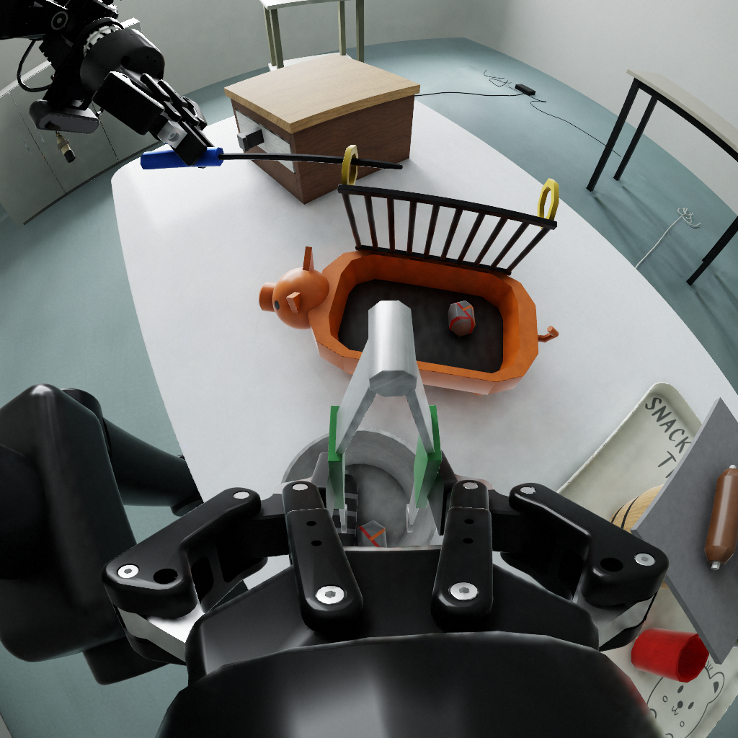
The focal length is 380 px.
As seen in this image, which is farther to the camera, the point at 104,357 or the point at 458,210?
the point at 104,357

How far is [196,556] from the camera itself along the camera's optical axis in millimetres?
86

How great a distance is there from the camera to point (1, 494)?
0.18 metres

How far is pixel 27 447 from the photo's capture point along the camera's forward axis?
25.2cm

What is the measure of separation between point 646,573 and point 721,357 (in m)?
1.94

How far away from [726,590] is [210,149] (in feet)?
1.63

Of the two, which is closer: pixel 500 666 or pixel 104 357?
pixel 500 666

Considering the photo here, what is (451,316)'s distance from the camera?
33.8 centimetres

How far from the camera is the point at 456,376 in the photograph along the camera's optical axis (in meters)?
0.30

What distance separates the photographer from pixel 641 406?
0.34 meters

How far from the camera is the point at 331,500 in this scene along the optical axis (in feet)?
0.48

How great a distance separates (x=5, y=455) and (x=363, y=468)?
0.31 metres

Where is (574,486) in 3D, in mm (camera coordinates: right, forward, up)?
(188, 307, -108)

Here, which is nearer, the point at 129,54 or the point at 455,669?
the point at 455,669

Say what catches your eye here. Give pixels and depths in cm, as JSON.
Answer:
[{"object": "poker", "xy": [206, 160], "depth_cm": 25.4}, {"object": "red cup", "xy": [655, 652], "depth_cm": 19.8}, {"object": "pig-shaped grill", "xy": [344, 333], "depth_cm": 34.8}, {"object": "striped grey capsule", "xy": [463, 320], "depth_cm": 32.9}, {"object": "side table", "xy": [723, 135], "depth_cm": 84.6}]

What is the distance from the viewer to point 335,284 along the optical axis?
1.101 ft

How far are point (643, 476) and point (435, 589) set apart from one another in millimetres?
364

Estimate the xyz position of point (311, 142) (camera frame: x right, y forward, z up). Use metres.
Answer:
(-0.068, 0.400, 0.271)
